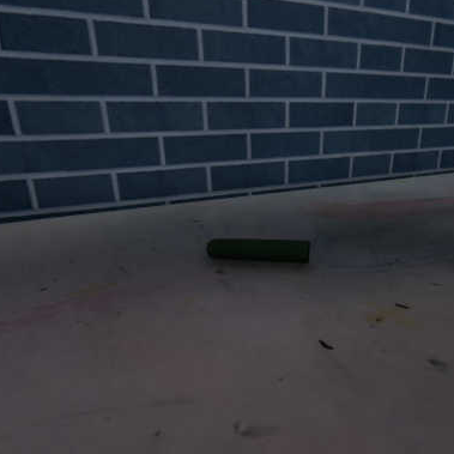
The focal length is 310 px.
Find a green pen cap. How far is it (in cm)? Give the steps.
Position in the image: (240, 253)
Opposite edges: (206, 249), (308, 251)
Size in pixels = sqrt((308 - 206)**2 + (251 - 249)**2) = 102 px
Real size ~ 5.8 cm
Depth = focal length * real size / size in pixels = 310 * 5.8 / 102 = 17.6 cm
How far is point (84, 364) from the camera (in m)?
0.099
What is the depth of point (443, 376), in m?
0.086
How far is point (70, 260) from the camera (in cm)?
20.2
